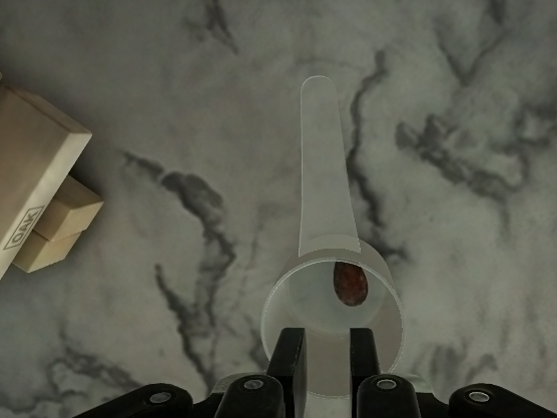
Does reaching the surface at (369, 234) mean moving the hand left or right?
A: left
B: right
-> B
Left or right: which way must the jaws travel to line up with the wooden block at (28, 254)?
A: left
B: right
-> A
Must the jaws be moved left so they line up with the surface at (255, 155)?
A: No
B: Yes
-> B
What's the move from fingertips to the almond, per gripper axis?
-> 0 in to the right; 0 in up; 2 in forward
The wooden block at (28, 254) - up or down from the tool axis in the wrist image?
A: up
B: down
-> A
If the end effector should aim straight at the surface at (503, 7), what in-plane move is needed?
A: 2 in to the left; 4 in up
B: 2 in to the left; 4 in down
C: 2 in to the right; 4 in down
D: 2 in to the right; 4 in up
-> D
